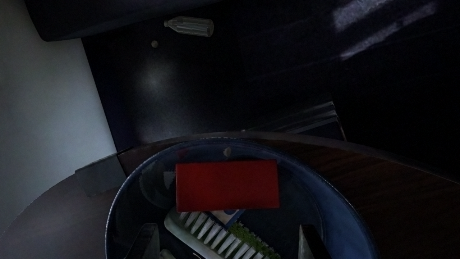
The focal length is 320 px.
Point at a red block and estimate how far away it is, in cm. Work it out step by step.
Pixel: (199, 190)
Edges: (176, 188), (278, 183)
Span in pixels = sqrt((278 - 176)^2 + (188 - 183)^2) = 102 px
Real span: about 6.1 cm
Distance = focal length * real span / span in pixels = 320 * 6.1 / 102 = 19.1 cm
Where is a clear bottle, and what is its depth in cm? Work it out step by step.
Pixel: (198, 24)
Edges: (163, 22), (213, 28)
Span in pixels = sqrt((213 - 163)^2 + (28 - 22)^2) = 50 px
Real span: about 20.7 cm
Distance = focal length * real span / span in pixels = 320 * 20.7 / 50 = 132.5 cm
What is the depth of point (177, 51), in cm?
136.8
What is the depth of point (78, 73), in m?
1.25
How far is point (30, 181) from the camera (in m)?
0.97
